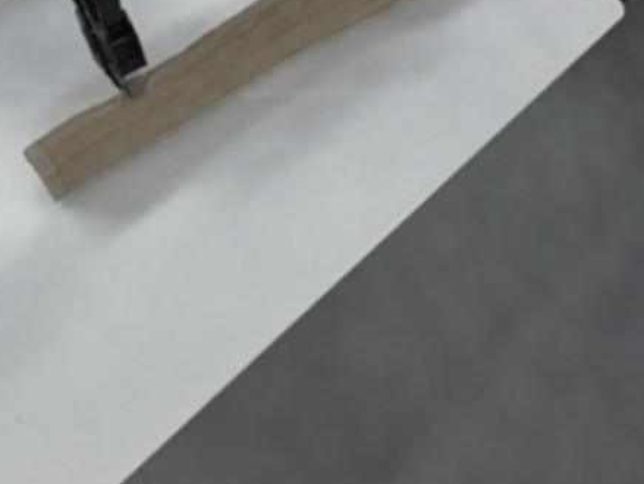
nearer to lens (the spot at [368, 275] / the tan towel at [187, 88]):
tan towel at [187, 88]
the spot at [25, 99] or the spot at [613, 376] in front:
spot at [25, 99]
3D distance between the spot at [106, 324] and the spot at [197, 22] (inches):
17.0
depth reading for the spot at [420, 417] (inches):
57.8
